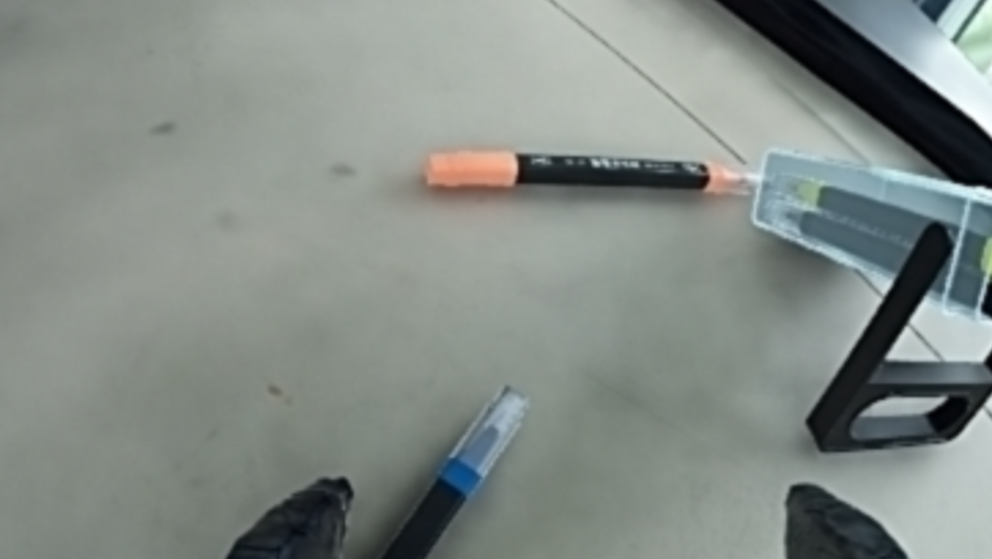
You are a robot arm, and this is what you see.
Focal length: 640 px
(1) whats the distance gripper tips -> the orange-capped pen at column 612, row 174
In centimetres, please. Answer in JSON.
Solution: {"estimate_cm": 16.2}
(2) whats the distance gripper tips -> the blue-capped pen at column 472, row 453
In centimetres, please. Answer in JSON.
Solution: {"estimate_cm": 6.5}
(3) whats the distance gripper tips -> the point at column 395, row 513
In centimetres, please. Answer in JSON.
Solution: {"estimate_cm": 7.6}
